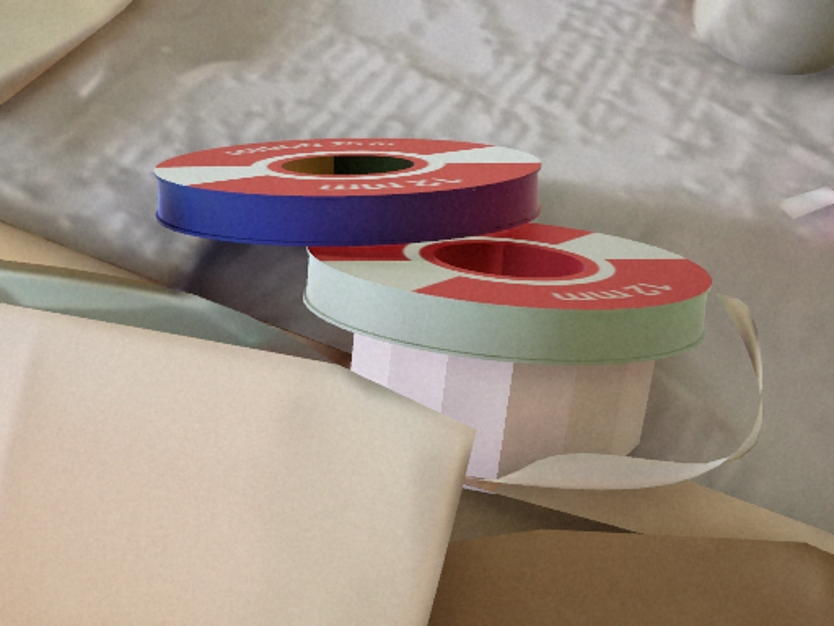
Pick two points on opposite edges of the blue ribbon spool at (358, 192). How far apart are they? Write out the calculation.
True size ≈ 9.1 cm
Opposite edges: (158, 192), (537, 192)
Size in the image = 537 - 158 = 379 px
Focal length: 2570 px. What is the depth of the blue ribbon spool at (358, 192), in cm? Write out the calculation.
Depth = focal length * true size / size in the image = 2570 * 9.1 / 379 = 61.7 cm
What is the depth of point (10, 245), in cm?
65.0
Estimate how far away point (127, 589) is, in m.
0.523
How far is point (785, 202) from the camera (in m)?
0.686
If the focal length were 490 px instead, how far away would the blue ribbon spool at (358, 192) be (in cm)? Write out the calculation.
Depth = focal length * true size / size in the image = 490 * 9.1 / 379 = 11.8 cm
